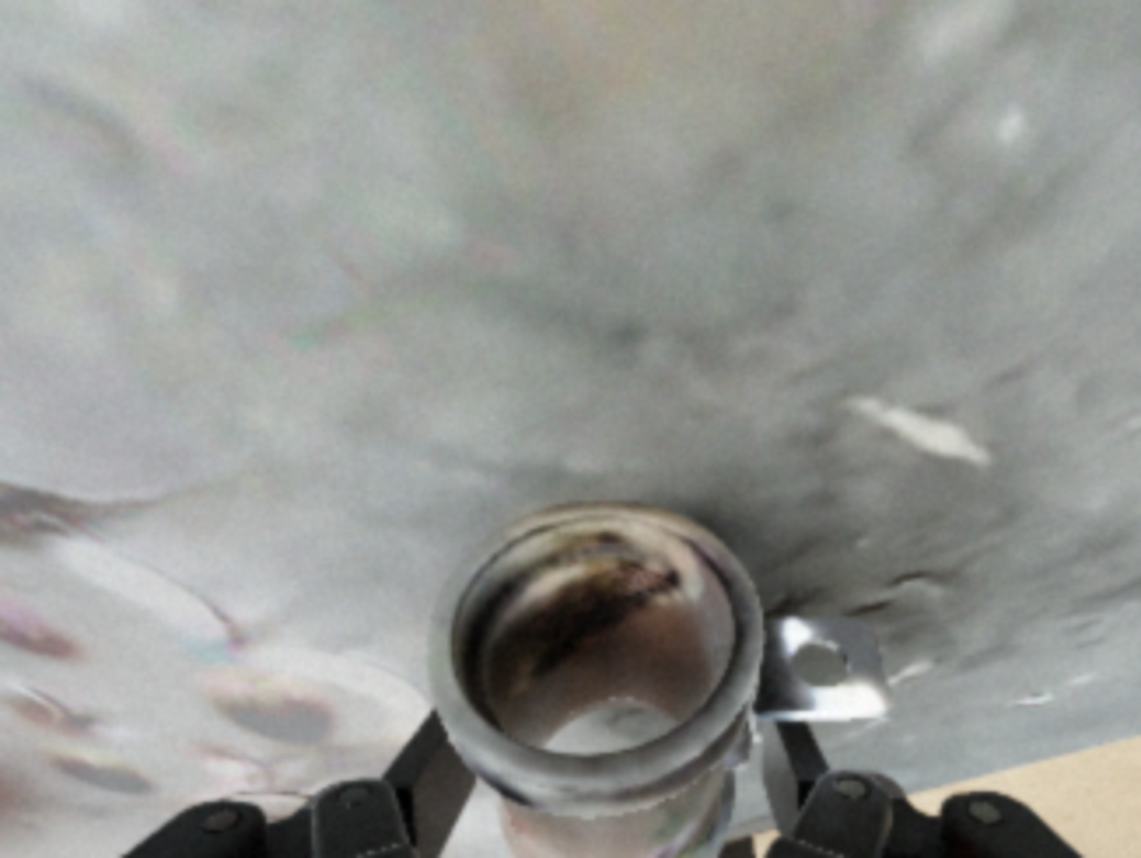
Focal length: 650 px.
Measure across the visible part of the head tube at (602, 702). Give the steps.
True size ≈ 5.5 cm
Edge pixels: (497, 800), (744, 570)
Size in pixels = √((744 − 497)² + (800 − 570)²) = 338 px
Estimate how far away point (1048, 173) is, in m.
0.086
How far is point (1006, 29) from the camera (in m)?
0.075
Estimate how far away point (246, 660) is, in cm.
17.2
